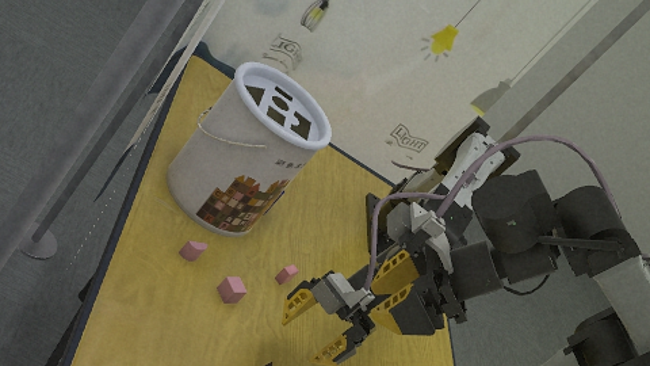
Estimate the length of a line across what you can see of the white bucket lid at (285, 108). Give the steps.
True span: about 17.8 cm
Edge pixels: (238, 67), (327, 144)
Span in pixels = sqrt((327 - 238)^2 + (144 - 67)^2) = 118 px
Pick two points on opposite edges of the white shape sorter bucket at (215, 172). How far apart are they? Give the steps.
True span: about 16.6 cm
Edge pixels: (193, 132), (273, 202)
Span in pixels = sqrt((273 - 193)^2 + (202 - 132)^2) = 106 px
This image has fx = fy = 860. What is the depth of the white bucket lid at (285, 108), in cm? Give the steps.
Distance = focal length * true span / span in pixels = 860 * 17.8 / 118 = 129.7 cm
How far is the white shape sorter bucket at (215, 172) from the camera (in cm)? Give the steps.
Distance = focal length * true span / span in pixels = 860 * 16.6 / 106 = 134.7 cm
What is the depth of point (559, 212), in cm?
91.7
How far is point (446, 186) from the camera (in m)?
1.209
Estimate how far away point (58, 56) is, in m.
2.783
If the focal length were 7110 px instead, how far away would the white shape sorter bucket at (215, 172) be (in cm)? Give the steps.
Distance = focal length * true span / span in pixels = 7110 * 16.6 / 106 = 1113.5 cm
